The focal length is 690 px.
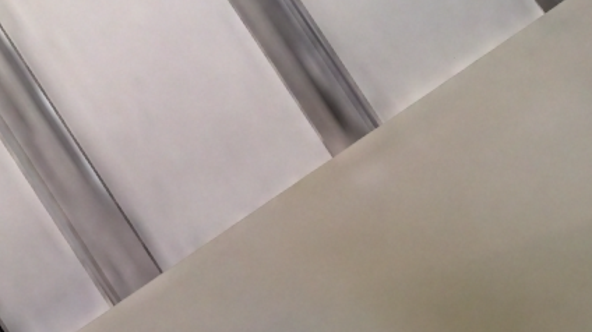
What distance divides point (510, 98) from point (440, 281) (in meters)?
0.03

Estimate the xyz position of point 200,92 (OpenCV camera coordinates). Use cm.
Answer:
(-1.4, -1.1, 10.3)

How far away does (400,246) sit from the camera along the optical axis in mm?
107

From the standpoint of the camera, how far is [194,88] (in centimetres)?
10.3

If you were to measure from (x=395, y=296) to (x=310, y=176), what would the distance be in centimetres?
2.2

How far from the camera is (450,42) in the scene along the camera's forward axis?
0.356 feet

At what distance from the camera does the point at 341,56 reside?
10.6 centimetres

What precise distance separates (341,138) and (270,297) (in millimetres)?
30

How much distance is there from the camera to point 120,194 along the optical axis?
102 millimetres

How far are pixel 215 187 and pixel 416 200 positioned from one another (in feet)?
0.10

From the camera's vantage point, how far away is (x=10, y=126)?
110 mm

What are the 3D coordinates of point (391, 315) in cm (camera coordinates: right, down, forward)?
(1.4, 2.2, 10.7)

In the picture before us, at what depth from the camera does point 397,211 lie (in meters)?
0.11

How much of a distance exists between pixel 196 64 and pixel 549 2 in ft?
0.21

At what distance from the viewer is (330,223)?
0.11 meters

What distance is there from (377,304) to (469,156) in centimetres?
2.6

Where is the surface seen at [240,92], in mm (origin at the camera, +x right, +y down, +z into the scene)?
(-8, -11, 104)

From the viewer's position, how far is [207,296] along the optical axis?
0.340 ft
